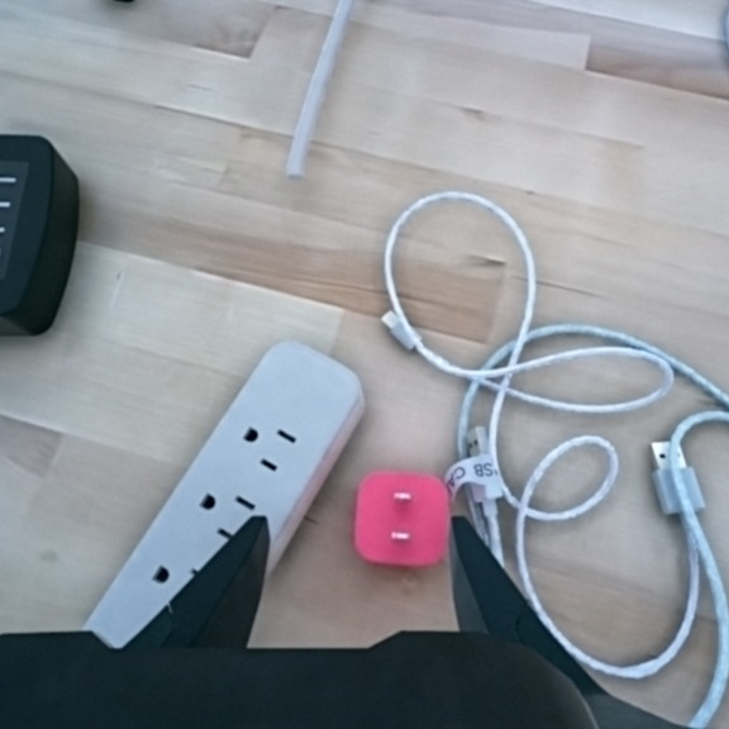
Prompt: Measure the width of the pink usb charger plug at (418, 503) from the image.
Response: 3.3 centimetres

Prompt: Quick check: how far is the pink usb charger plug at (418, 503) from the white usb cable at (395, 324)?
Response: 8.9 centimetres

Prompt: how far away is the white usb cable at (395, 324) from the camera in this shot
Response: 24.4 centimetres

